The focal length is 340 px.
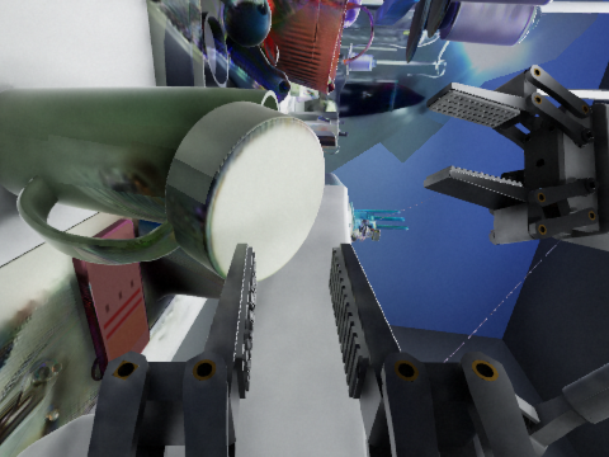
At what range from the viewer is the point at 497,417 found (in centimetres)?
8.0

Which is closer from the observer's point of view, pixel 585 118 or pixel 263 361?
pixel 263 361

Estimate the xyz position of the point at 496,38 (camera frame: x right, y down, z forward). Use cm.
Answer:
(26.4, -26.4, 49.2)

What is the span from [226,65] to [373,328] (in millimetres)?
437

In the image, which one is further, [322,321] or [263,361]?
[322,321]

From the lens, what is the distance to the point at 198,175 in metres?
0.141

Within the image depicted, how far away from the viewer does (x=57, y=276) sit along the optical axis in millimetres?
253

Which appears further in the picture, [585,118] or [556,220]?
[585,118]

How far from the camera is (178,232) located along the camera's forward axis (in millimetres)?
157

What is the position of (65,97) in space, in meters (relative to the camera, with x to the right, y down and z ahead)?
(-0.140, -0.076, 0.184)

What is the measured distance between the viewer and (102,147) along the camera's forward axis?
173 millimetres

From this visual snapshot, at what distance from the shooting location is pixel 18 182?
191 mm

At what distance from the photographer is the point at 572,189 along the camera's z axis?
0.751 feet

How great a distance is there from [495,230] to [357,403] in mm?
150

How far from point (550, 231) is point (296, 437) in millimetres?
189

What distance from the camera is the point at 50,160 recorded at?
179 mm

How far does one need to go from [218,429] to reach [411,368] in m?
0.050
